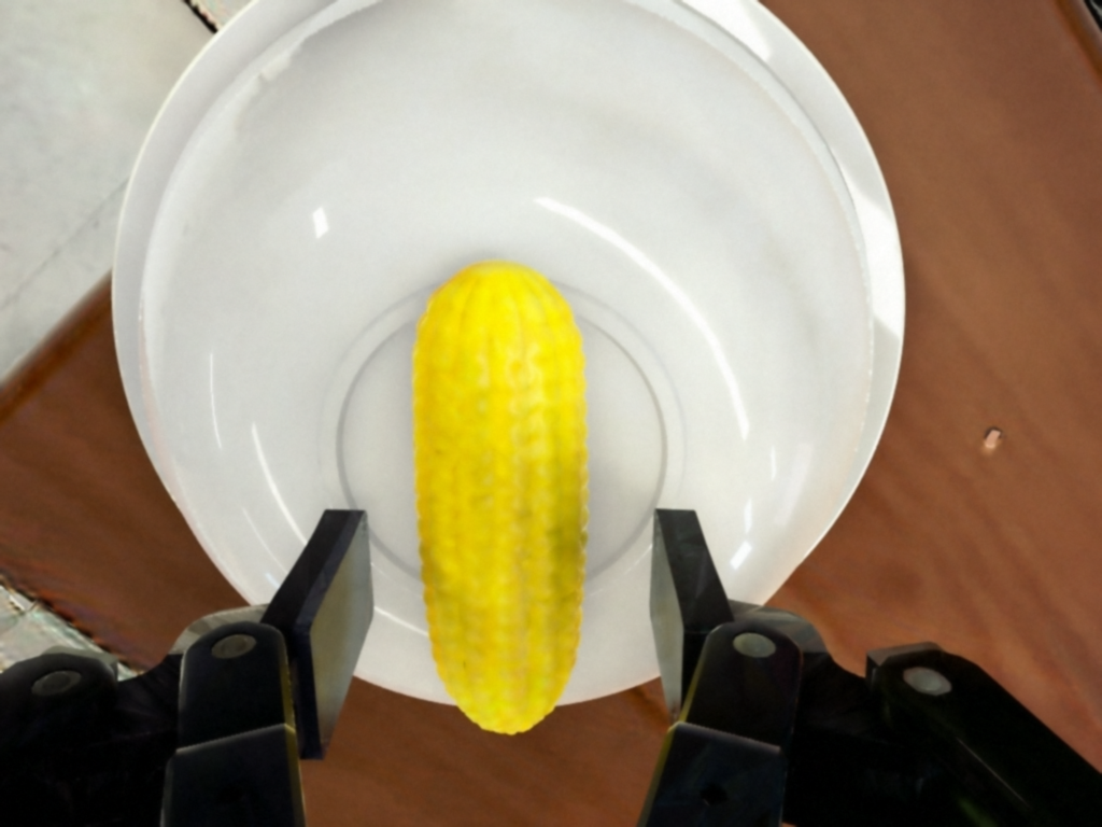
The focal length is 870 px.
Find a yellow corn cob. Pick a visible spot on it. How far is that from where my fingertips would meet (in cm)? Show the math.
Where the fingertips would meet: pixel (512, 552), depth ≈ 15.5 cm
Yellow corn cob: pixel (472, 326), depth ≈ 13.2 cm
Forward = object depth − fingertip depth = 13.2 − 15.5 = -2.3 cm
Right of the fingertips ≈ -0.5 cm
Down from the fingertips ≈ -3.8 cm
Total distance = √(forward² + right² + down²) = √((-2.3)² + (-0.5)² + (-3.8)²) = 4.5 cm
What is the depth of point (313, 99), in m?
0.163
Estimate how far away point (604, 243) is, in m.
0.156
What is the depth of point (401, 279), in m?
0.157
